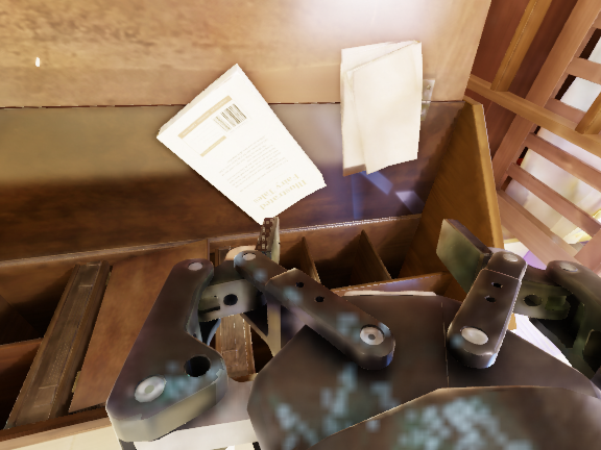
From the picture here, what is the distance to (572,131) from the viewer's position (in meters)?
0.678

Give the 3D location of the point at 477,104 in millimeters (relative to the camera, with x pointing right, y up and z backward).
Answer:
(267, 181, -441)

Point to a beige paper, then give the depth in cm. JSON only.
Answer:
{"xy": [387, 71], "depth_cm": 38.6}

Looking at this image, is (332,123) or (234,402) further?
(332,123)

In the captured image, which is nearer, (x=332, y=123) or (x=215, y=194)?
(x=332, y=123)

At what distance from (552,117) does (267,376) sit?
3.215 ft

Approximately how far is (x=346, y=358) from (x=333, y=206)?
0.466 m

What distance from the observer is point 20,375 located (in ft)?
1.409

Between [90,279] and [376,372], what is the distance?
51.9cm

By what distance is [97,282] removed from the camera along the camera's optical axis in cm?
46.6

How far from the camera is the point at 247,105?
35.9cm

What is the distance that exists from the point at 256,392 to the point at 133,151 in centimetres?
40.8

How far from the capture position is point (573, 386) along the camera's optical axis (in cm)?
6.7

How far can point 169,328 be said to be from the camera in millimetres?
82

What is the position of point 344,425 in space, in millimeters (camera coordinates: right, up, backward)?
(9, -41, -61)

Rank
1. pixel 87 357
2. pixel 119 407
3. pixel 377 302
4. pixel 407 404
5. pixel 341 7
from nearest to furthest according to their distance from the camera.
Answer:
pixel 407 404 → pixel 119 407 → pixel 377 302 → pixel 341 7 → pixel 87 357

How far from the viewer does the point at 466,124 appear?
0.454 meters

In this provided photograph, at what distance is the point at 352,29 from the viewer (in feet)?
1.205
